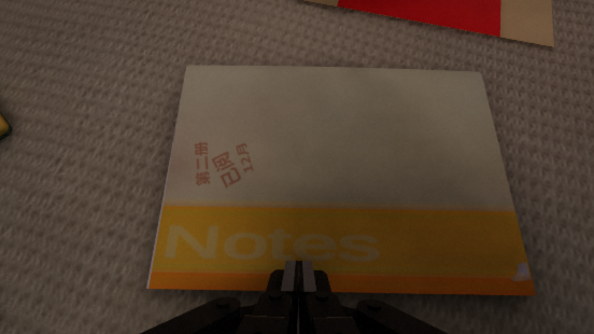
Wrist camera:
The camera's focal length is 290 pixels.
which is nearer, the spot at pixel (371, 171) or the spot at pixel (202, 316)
spot at pixel (202, 316)
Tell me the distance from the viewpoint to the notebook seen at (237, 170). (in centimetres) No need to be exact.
18
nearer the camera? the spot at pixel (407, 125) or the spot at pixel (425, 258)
spot at pixel (425, 258)
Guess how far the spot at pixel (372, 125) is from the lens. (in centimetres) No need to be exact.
20
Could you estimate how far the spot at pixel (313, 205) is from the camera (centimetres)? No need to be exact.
17
